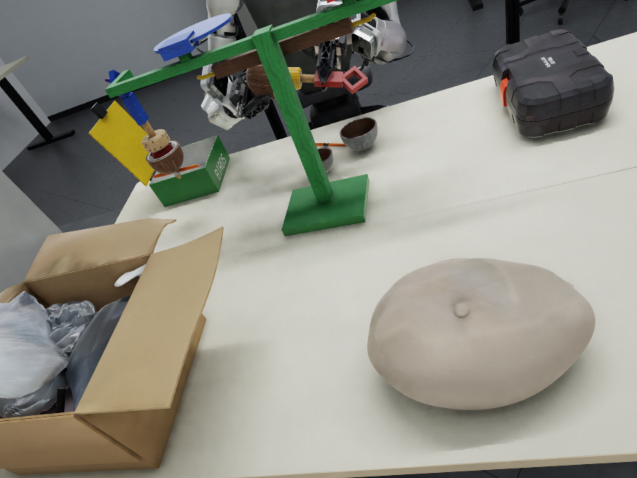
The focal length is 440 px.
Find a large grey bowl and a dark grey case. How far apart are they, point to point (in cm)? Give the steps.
Large grey bowl: at (360, 133), depth ~ 91.9 cm
Dark grey case: at (532, 78), depth ~ 74.1 cm
Gap across the image ~ 27.1 cm
Depth gap = 91.9 - 74.1 = 17.8 cm
Distance = sqrt(gap across the image**2 + depth gap**2) = sqrt(27.1**2 + 17.8**2) = 32.4 cm
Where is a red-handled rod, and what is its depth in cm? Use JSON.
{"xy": [341, 78], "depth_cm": 76.8}
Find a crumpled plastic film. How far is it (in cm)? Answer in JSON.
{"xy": [77, 318], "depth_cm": 63.4}
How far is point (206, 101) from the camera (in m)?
0.944
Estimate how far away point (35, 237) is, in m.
0.898
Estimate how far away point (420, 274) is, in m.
0.503
